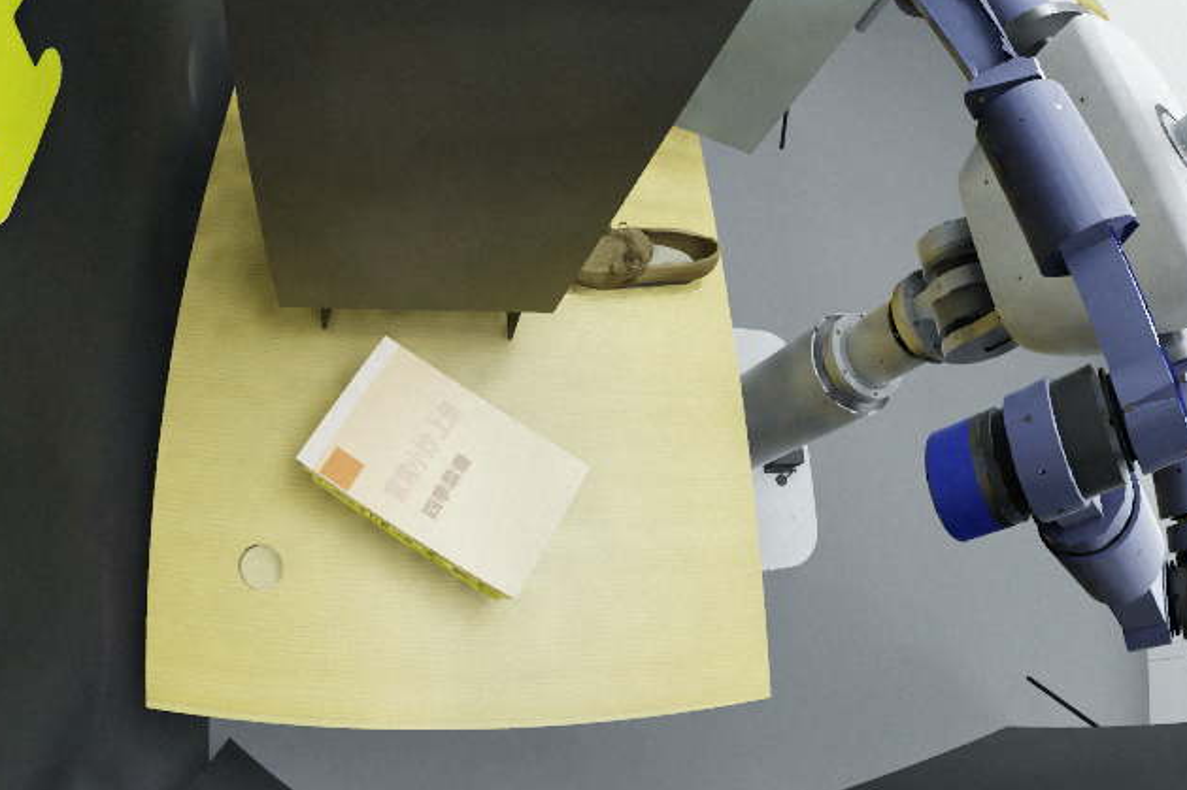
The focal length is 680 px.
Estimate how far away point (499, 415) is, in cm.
73.7
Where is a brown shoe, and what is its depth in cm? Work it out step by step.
Location: (640, 255)
Opposite edges: (649, 228), (649, 286)
Size in pixels = 286 - 228 = 58 px
Real size: about 8.4 cm
Depth = focal length * real size / size in pixels = 680 * 8.4 / 58 = 98.5 cm
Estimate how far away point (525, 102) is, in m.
0.46
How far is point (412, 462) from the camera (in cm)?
69.2
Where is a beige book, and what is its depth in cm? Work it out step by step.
Location: (442, 459)
Opposite edges: (338, 399), (550, 535)
Size in pixels = sqrt((550 - 338)^2 + (535 - 399)^2) = 252 px
Real size: about 26.7 cm
Depth = focal length * real size / size in pixels = 680 * 26.7 / 252 = 72.0 cm
